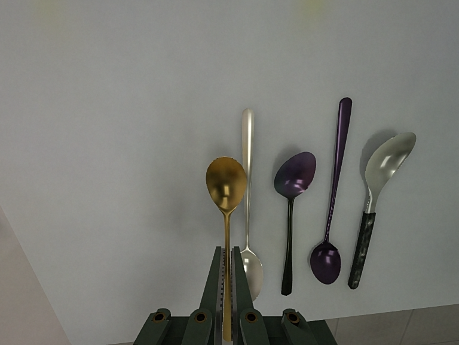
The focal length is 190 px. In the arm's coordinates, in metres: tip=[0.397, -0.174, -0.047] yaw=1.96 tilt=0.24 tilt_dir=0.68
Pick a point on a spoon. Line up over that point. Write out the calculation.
Spoon: at (300, 173)
Where the gripper would land: (225, 229)
Gap right in the image ~ 0.075 m
Gap up in the image ~ 0.067 m
Image right, in the arm's axes = (cos(yaw), sin(yaw)) = (cos(1.96), sin(1.96)) = (-0.379, 0.925)
Image up, in the arm's axes = (-sin(yaw), cos(yaw)) = (-0.925, -0.379)
Move = gap right * image right + gap up * image up = 0.075 * (-0.379, 0.925) + 0.067 * (-0.925, -0.379) = (-0.090, 0.044) m
Target = tip + move = (0.397, -0.174) + (-0.090, 0.044) = (0.307, -0.130) m
Distance to move = sqrt((-0.090)**2 + 0.044**2) = 0.100 m
Lined up to begin with (within 0.02 m)? 0.100 >= 0.02, so no
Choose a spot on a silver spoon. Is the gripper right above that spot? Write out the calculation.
Silver spoon: at (388, 163)
Where the gripper would land: (225, 229)
Gap right in the image ~ 0.169 m
Gap up in the image ~ 0.074 m
Image right, in the arm's axes = (cos(yaw), sin(yaw)) = (cos(1.96), sin(1.96)) = (-0.379, 0.925)
Image up, in the arm's axes = (-sin(yaw), cos(yaw)) = (-0.925, -0.379)
Move = gap right * image right + gap up * image up = 0.169 * (-0.379, 0.925) + 0.074 * (-0.925, -0.379) = (-0.133, 0.128) m
Target = tip + move = (0.397, -0.174) + (-0.133, 0.128) = (0.264, -0.046) m
Distance to move = sqrt((-0.133)**2 + 0.128**2) = 0.185 m
Lined up (within 0.02 m)? 0.185 >= 0.02, so no
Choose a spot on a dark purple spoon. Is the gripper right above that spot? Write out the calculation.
Dark purple spoon: at (321, 257)
Where the gripper would land: (225, 229)
Gap right in the image ~ 0.117 m
Gap up in the image ~ -0.045 m
Image right, in the arm's axes = (cos(yaw), sin(yaw)) = (cos(1.96), sin(1.96)) = (-0.379, 0.925)
Image up, in the arm's axes = (-sin(yaw), cos(yaw)) = (-0.925, -0.379)
Move = gap right * image right + gap up * image up = 0.117 * (-0.379, 0.925) + (-0.045) * (-0.925, -0.379) = (-0.003, 0.125) m
Target = tip + move = (0.397, -0.174) + (-0.003, 0.125) = (0.394, -0.049) m
Distance to move = sqrt((-0.003)**2 + 0.125**2) = 0.125 m
Lined up (within 0.02 m)? 0.125 >= 0.02, so no
